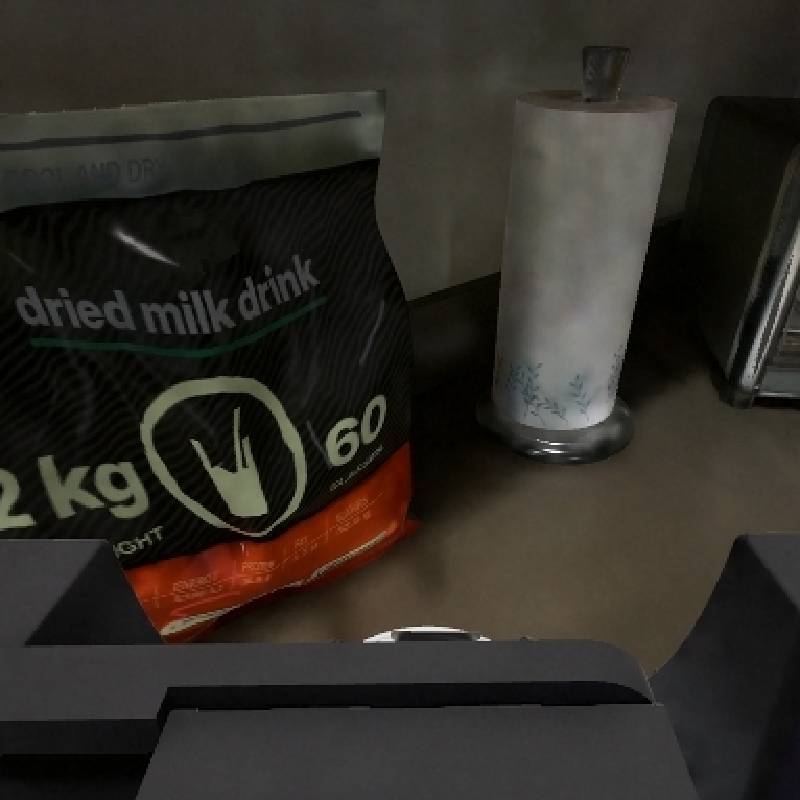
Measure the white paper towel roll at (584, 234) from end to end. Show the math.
Actual size ≈ 28.0 cm
Edges: (568, 430), (596, 104)
Size in the image = √((596 - 568)² + (430 - 104)²) = 327 px
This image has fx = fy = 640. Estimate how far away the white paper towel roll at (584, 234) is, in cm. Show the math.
Depth = focal length × actual size / size in the image = 640 × 28.0 / 327 = 54.8 cm
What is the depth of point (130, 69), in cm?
40.8
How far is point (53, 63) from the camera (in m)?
0.381
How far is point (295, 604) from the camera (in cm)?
45.3
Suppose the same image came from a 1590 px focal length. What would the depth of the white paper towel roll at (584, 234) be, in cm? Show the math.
Depth = focal length × actual size / size in the image = 1590 × 28.0 / 327 = 136.1 cm
